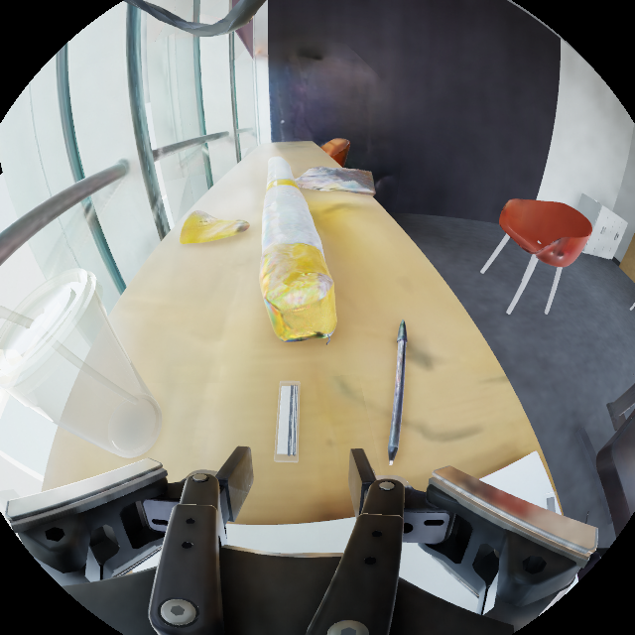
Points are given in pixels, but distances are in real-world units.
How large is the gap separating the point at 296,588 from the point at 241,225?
0.447m

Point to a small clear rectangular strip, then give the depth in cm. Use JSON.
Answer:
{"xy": [285, 440], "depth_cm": 16.5}

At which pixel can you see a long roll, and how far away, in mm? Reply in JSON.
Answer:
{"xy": [298, 283], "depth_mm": 202}

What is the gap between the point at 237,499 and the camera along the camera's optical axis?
0.270 ft

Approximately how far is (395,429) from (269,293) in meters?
0.142

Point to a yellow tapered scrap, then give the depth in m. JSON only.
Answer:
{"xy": [207, 224], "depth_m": 0.403}

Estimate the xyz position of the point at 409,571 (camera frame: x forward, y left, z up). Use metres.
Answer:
(0.088, -0.052, -0.144)

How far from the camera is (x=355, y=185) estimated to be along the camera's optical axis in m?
0.598

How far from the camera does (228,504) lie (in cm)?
7.4

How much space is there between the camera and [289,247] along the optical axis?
0.250 meters

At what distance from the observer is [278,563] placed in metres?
0.038

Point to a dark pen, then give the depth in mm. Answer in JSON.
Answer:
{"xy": [402, 343], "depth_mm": 225}

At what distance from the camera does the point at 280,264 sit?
0.224 metres

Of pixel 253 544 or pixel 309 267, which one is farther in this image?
pixel 309 267

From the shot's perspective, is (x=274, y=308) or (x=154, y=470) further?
(x=274, y=308)

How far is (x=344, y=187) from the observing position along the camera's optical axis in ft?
1.947

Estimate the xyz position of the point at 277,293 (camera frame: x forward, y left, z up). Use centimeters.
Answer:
(20.2, 3.2, 1.9)

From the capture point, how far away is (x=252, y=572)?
0.033 meters

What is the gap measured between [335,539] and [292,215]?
33.3 cm

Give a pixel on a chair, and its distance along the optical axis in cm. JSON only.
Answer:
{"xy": [560, 244], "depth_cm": 92.5}

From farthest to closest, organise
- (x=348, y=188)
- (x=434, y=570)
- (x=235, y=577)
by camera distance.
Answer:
1. (x=348, y=188)
2. (x=434, y=570)
3. (x=235, y=577)

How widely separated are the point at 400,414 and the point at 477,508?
0.442ft
